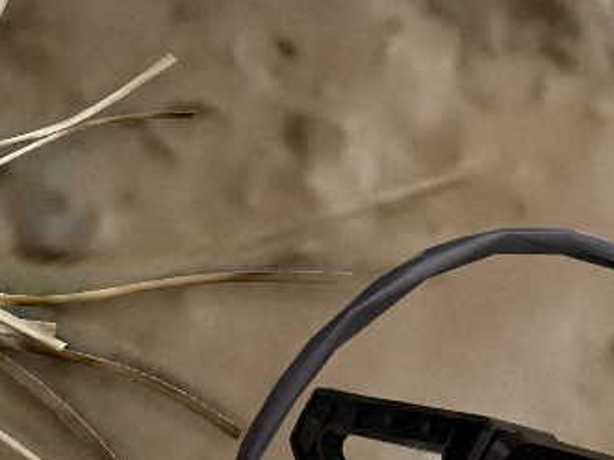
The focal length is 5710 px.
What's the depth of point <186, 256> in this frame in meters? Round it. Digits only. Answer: 2.0
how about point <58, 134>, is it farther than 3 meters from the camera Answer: no
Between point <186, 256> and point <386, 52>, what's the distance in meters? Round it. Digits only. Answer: 0.1
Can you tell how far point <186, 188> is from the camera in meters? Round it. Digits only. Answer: 2.0
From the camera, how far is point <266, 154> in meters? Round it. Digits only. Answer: 2.0
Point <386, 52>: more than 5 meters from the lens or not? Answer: no
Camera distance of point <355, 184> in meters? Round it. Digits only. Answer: 2.0
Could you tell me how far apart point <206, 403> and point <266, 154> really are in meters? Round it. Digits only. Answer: 0.1
